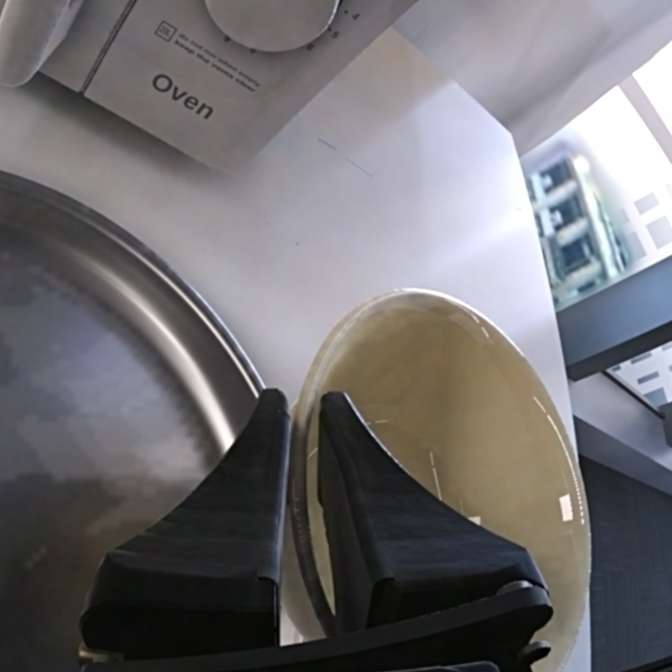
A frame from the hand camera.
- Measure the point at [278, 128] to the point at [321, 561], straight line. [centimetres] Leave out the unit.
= 16.6
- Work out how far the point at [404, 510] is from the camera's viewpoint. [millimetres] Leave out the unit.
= 78
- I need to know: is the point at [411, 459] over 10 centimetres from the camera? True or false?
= true
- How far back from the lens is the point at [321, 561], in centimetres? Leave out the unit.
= 16.2
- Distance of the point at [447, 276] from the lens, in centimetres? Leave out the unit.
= 37.2
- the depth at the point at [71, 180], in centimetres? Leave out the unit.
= 20.2
